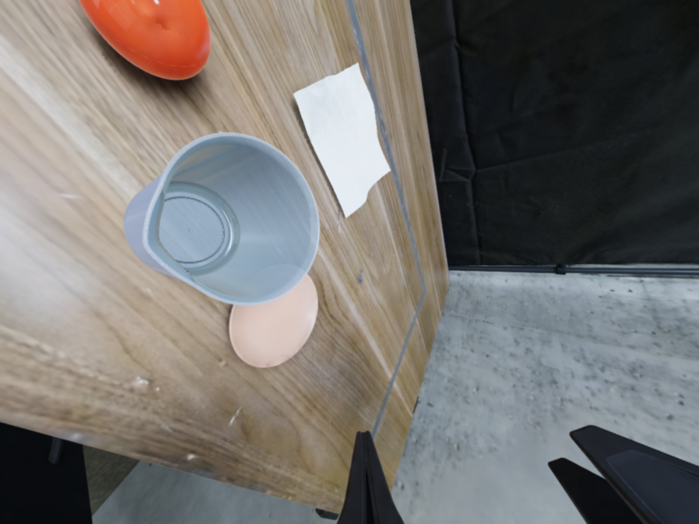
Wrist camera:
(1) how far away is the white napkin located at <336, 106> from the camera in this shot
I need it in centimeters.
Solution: Estimated at 26.6 cm.
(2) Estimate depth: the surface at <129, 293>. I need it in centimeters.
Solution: 13.5 cm or so.
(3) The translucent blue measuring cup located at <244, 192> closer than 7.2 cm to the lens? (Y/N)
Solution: N
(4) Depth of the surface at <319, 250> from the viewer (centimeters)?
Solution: I'd estimate 26.8 cm.
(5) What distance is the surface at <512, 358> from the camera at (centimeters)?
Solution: I'd say 61.5 cm.
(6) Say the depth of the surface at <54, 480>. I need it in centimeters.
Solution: It's roughly 28.7 cm from the lens.
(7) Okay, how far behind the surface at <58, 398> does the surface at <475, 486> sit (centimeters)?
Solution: The surface at <475, 486> is 34.7 cm farther back.
